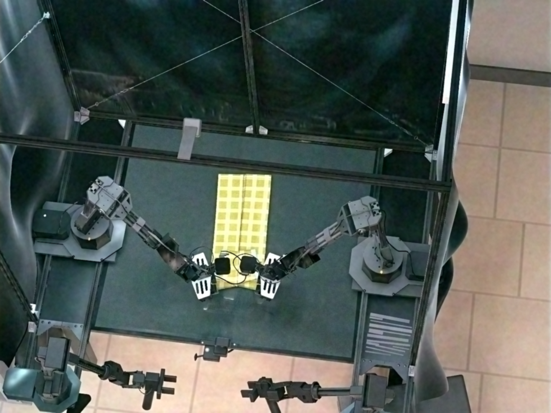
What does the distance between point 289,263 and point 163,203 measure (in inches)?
23.18

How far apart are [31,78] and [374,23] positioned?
39.94 inches

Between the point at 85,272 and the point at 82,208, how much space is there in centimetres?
21.0

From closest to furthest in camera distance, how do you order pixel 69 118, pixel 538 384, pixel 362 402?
pixel 362 402 < pixel 69 118 < pixel 538 384

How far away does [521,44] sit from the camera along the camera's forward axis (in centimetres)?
533.0

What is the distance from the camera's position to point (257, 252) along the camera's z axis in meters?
4.456

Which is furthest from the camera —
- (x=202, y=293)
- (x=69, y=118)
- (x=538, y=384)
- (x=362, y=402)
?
(x=538, y=384)

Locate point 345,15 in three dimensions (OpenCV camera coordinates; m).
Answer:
(0.199, -0.544, 3.943)

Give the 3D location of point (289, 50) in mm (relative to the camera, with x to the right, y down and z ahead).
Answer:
(41, -470, 4155)

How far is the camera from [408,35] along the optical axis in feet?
13.101

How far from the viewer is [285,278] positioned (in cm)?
442.4

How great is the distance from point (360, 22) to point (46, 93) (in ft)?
3.283

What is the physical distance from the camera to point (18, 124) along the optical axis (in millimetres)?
4020

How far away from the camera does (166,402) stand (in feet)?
16.574

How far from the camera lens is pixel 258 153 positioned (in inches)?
181.87

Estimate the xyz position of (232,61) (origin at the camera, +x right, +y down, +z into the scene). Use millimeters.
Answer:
(-133, -448, 4261)

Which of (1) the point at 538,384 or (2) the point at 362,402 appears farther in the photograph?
(1) the point at 538,384

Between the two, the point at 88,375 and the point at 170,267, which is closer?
the point at 170,267

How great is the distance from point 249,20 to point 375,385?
1.117 metres

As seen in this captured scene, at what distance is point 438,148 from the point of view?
4.201 m

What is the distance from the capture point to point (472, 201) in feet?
17.577

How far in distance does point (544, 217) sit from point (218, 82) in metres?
1.592
